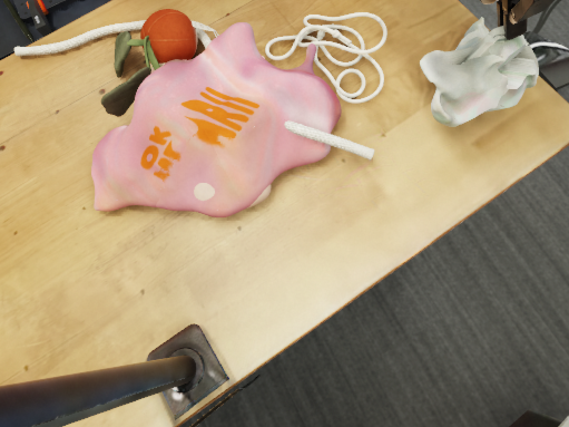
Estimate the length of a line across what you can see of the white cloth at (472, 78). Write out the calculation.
Physical size ≈ 12.2 cm
Opposite edges: (431, 106), (526, 42)
Size in the image = √((526 - 431)² + (106 - 42)²) = 115 px
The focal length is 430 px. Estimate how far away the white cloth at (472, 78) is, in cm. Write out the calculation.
Distance = focal length · physical size / size in the image = 430 · 12.2 / 115 = 45.6 cm
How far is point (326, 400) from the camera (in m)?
1.24
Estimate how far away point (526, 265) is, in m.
1.33
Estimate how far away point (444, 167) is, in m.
0.56
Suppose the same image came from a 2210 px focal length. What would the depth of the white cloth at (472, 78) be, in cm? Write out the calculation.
Distance = focal length · physical size / size in the image = 2210 · 12.2 / 115 = 234.5 cm
